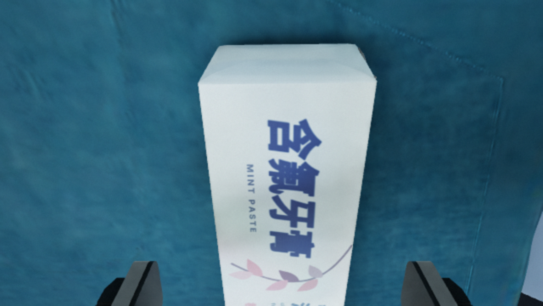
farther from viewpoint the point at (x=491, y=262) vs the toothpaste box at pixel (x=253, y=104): point at (x=491, y=262)
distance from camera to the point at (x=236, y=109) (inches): 4.6
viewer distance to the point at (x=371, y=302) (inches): 9.2
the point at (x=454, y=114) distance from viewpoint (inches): 6.4
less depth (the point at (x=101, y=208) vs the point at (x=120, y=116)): point at (x=120, y=116)
